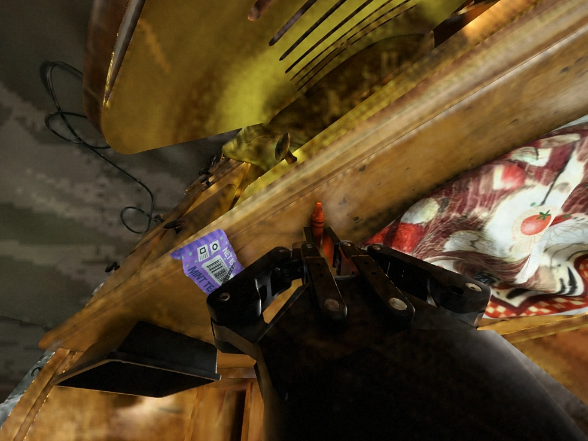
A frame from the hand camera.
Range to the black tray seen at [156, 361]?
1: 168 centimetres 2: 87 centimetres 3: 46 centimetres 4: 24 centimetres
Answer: 4: 24 centimetres
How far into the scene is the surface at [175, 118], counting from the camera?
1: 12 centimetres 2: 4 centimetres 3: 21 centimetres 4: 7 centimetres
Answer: 1: 12 centimetres
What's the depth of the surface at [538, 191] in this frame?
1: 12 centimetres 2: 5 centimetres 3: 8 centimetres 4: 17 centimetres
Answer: 1: 12 centimetres
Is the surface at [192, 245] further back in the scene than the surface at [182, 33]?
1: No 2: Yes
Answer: 2: Yes
